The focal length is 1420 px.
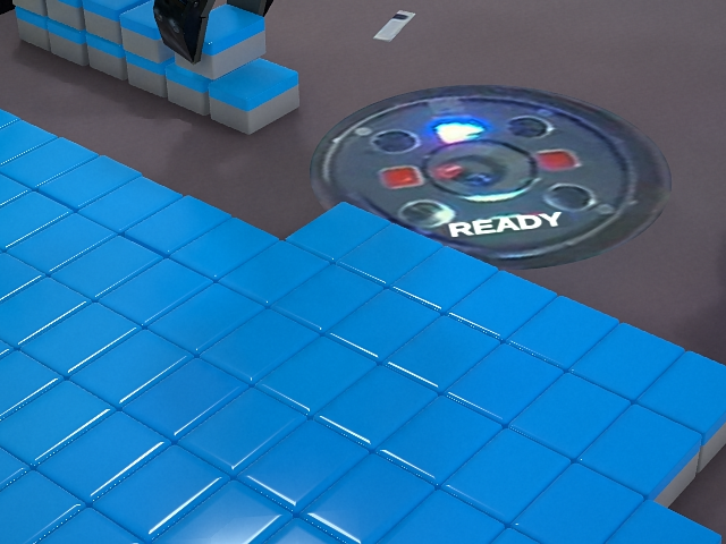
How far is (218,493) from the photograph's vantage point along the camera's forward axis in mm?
616

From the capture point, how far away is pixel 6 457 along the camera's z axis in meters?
0.64

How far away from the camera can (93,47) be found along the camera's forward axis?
998 mm

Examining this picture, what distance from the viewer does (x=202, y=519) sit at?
0.60 meters

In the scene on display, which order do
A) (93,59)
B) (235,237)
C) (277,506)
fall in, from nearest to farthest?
(277,506) → (235,237) → (93,59)

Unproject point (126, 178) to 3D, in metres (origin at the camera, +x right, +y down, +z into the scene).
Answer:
(-0.139, -0.055, 0.835)

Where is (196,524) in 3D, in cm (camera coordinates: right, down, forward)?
(-7.0, 10.7, 60.1)

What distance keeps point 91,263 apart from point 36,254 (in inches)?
1.28

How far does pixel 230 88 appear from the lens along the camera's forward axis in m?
0.93

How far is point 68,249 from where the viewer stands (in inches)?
30.43

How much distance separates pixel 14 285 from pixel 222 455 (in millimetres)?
180

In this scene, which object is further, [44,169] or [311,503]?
[44,169]

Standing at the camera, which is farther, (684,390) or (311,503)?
(684,390)

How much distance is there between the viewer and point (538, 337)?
705mm

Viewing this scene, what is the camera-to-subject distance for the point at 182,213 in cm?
80.2

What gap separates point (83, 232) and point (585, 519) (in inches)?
13.22

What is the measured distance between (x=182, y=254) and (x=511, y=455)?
23.1 centimetres
